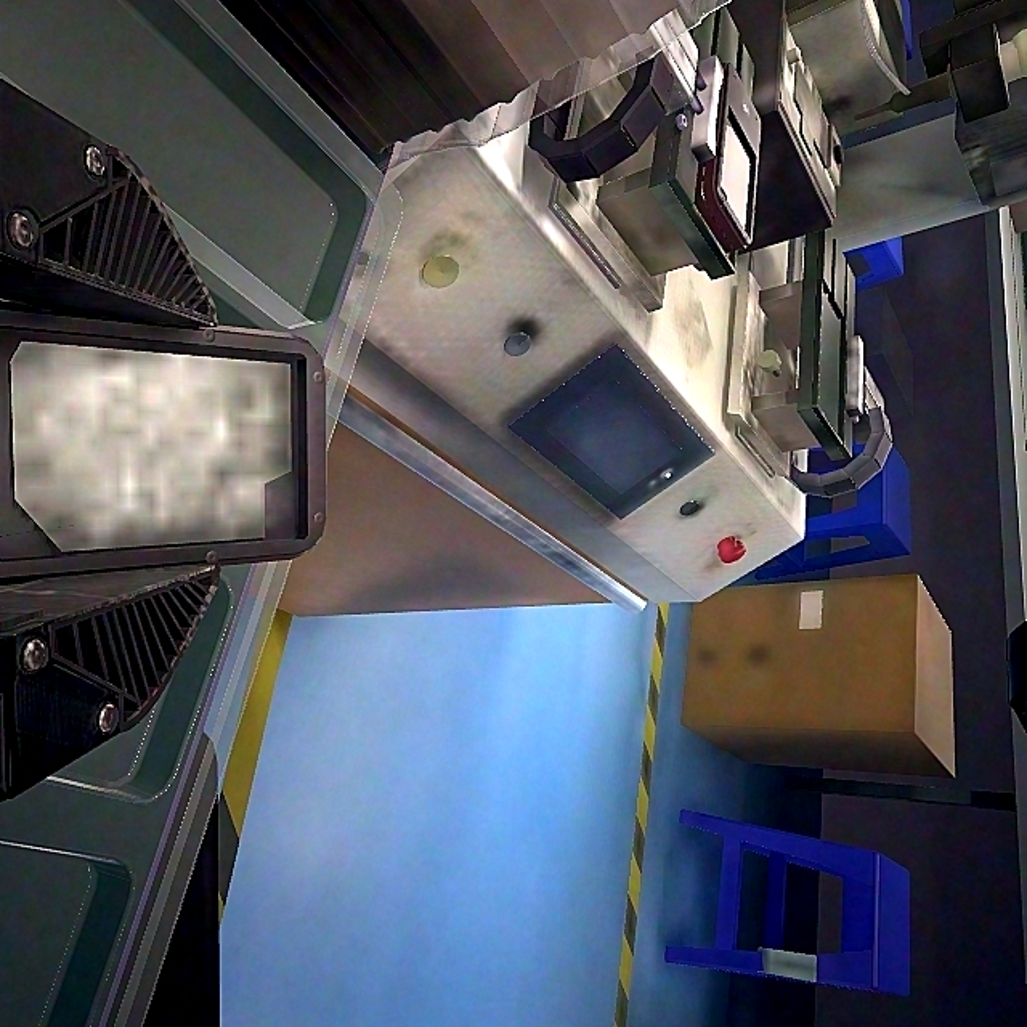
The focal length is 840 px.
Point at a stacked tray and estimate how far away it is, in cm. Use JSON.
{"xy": [490, 69], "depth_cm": 30.2}
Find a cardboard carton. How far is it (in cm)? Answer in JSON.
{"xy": [788, 684], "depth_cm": 197.1}
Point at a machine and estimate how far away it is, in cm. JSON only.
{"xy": [819, 318], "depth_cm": 66.0}
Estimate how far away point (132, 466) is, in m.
0.18
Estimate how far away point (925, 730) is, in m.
1.85
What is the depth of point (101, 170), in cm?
13.9
